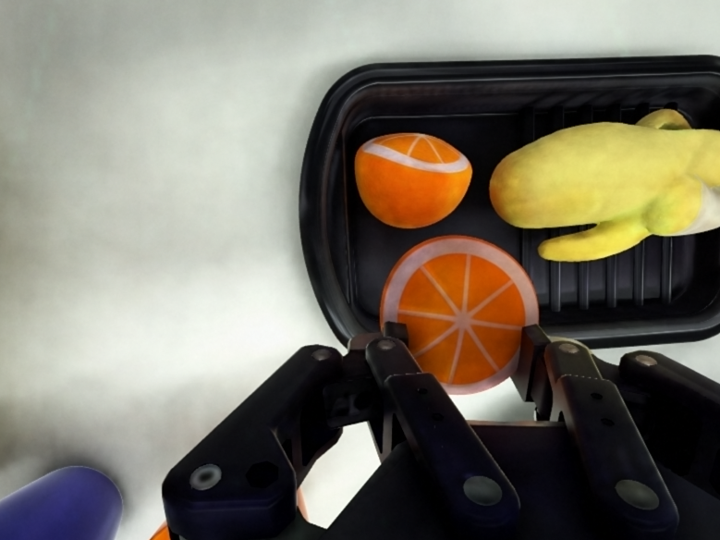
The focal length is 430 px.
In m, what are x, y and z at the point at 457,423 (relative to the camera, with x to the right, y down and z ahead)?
(0.019, 0.031, 0.086)

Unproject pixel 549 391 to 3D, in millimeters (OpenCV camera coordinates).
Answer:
(55, 35, 125)

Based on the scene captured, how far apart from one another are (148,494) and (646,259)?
32.9 cm

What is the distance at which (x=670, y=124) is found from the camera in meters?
0.220

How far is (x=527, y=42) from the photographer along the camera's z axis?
0.248 meters

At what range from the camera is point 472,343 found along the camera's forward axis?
142mm

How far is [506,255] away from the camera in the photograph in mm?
144

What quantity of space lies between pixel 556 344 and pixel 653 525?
0.064m

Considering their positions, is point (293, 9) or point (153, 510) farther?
point (153, 510)

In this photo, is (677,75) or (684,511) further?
(677,75)

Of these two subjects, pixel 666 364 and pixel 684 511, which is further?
pixel 666 364

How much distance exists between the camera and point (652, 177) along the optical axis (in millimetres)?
195

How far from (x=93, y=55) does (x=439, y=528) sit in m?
0.271

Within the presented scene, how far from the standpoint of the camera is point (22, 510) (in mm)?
194

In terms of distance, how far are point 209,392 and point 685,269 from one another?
0.970 ft

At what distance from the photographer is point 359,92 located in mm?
214

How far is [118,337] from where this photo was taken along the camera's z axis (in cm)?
24.5

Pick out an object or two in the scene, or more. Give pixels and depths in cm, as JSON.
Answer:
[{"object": "plush banana", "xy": [689, 183], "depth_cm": 19.4}, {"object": "halved toy orange", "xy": [458, 279], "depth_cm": 14.1}]
